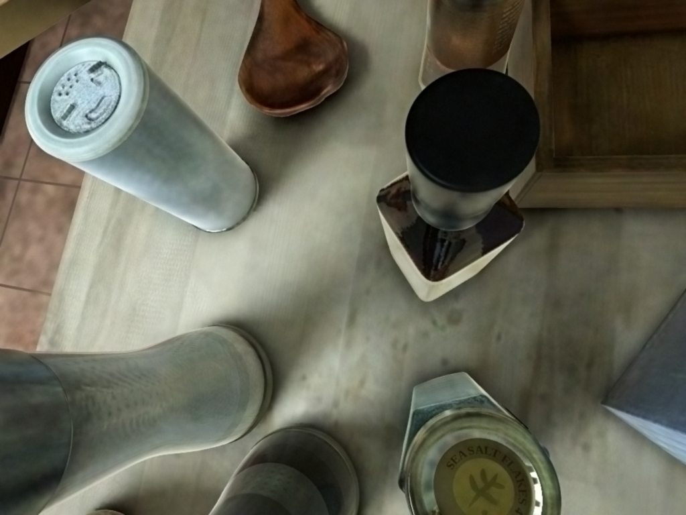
how far is it the brown wooden utensil at (285, 58) to the surface at (640, 119)
I need it in cm. Just the number. Answer: 20.5
Determine whether the tall cylindrical shaker at (158, 141) or the surface at (578, 147) is closer to the camera. Answer: tall cylindrical shaker at (158, 141)
Tell me if the dark bottle at (442, 256) is nearer to the camera than 9 cm. Answer: Nope
What's the distance from my viewpoint to the brown wooden utensil at (285, 58), in cm? Just the number. Answer: 26.2
distance camera the surface at (640, 119)
I need it in cm. Just the number. Answer: 21.5
Of the two, the surface at (90, 29) and the surface at (630, 22), which one is farther back? Answer: surface at (90, 29)
Tell me the distance between the camera and the surface at (266, 322). I need it in cm. Just the number. Answer: 23.8
Report the point-to-point distance between the tall cylindrical shaker at (158, 141) and the dark bottle at (442, 256). I need it in cm. Just the number. Answer: 11.7
